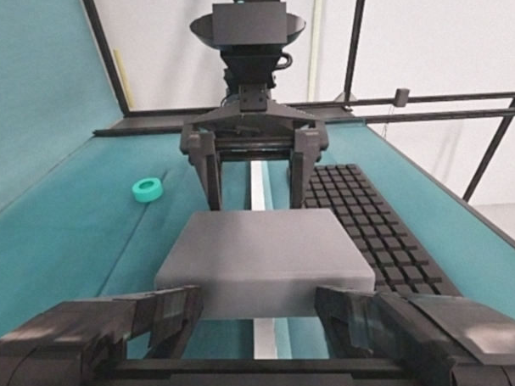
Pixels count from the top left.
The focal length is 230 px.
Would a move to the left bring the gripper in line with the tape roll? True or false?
true
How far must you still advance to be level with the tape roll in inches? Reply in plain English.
About 9.0 inches, forward only.
